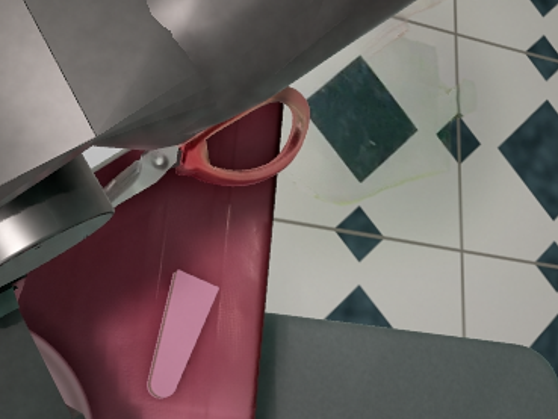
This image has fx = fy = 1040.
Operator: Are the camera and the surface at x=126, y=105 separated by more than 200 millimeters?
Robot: yes
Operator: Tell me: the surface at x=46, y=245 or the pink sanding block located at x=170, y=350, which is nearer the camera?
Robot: the surface at x=46, y=245
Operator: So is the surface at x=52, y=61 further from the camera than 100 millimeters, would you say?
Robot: yes
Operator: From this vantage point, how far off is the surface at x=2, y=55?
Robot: 291 millimeters
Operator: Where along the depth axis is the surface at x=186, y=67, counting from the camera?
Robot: 305 millimeters
